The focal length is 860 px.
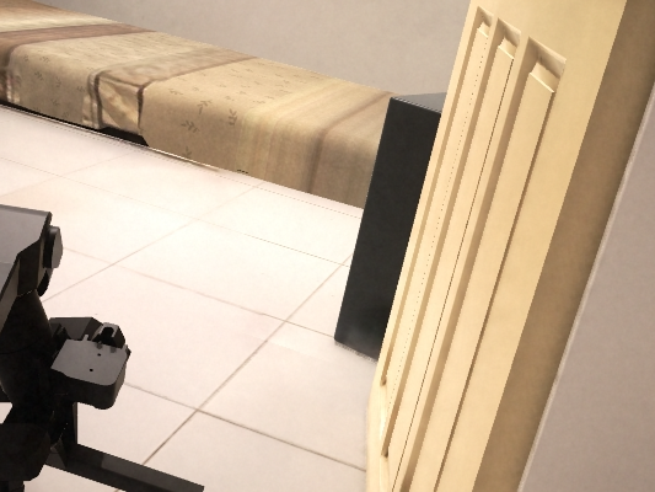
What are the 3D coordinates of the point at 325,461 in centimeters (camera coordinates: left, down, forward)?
(0.4, 33.1, 132.1)

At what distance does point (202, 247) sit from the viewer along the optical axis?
80.24 inches

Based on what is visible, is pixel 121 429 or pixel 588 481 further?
pixel 121 429

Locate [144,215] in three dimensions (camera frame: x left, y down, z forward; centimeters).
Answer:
(45.7, -7.5, 215.8)

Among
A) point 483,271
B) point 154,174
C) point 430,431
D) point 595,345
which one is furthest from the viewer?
point 154,174

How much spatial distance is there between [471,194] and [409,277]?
0.398 m

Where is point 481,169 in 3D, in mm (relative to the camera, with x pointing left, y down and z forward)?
(-162, -81, 906)

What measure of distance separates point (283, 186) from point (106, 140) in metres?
0.578

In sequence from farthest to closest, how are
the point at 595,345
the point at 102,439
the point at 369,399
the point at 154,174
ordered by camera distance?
the point at 154,174
the point at 369,399
the point at 102,439
the point at 595,345

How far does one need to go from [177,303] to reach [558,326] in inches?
48.66

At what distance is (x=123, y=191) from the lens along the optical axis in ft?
7.539

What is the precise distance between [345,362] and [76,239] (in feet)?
2.298

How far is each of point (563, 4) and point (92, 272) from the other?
1319 millimetres

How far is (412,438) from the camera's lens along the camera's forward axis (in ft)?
3.117

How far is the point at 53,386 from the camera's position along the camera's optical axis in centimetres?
75.1

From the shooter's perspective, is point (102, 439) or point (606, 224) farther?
point (102, 439)

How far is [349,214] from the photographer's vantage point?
2523 mm

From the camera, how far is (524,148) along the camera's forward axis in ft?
2.375

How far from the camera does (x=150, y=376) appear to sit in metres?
1.448

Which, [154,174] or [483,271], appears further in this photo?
[154,174]

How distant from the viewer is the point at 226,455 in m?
1.284

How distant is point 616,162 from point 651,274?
7.5 centimetres

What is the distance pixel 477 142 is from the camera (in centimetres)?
96.6
